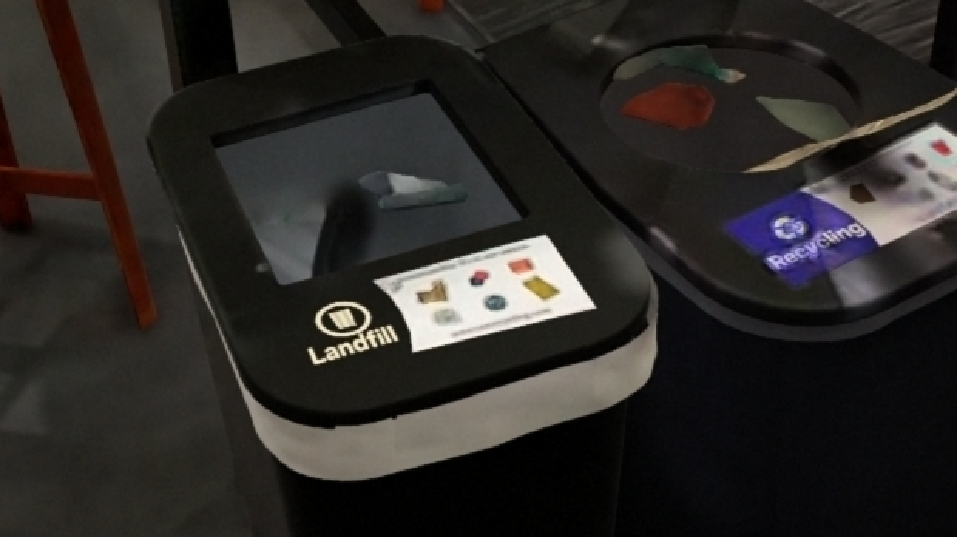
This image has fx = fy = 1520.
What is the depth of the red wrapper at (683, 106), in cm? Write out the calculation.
Actual size ~ 6.2 cm
Endpoints: (633, 98), (711, 111)
Size in the image = sqrt((711 - 633)**2 + (111 - 98)**2) = 79 px
Depth = focal length * actual size / size in the image = 1520 * 6.2 / 79 = 119.3 cm
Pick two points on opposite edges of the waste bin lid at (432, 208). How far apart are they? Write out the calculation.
Actual size ~ 28.1 cm
Endpoints: (200, 280), (569, 167)
Size in the image = sqrt((569 - 200)**2 + (280 - 167)**2) = 386 px
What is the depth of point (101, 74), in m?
2.287
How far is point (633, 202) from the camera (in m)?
1.067
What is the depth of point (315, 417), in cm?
92.1
